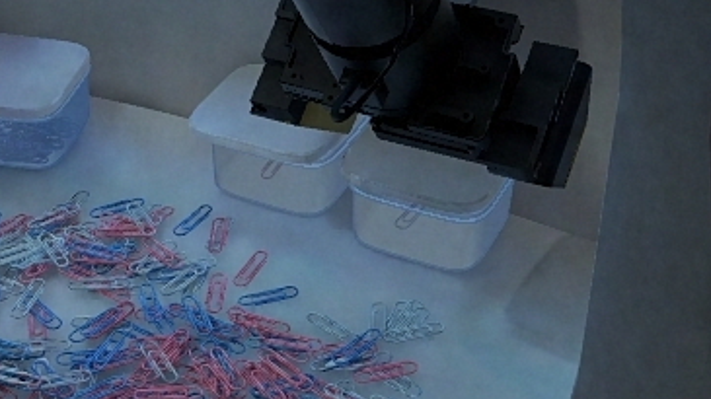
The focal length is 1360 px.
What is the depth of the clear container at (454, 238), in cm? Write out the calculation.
Real size ≈ 7.9 cm
Opposite edges: (352, 229), (504, 224)
Size in the image = √((504 - 352)² + (229 - 224)²) = 152 px
Distance = focal length · real size / size in the image = 1360 · 7.9 / 152 = 70.7 cm
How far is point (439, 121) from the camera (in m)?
0.571
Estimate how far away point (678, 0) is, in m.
0.231
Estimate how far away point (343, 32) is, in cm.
51.7
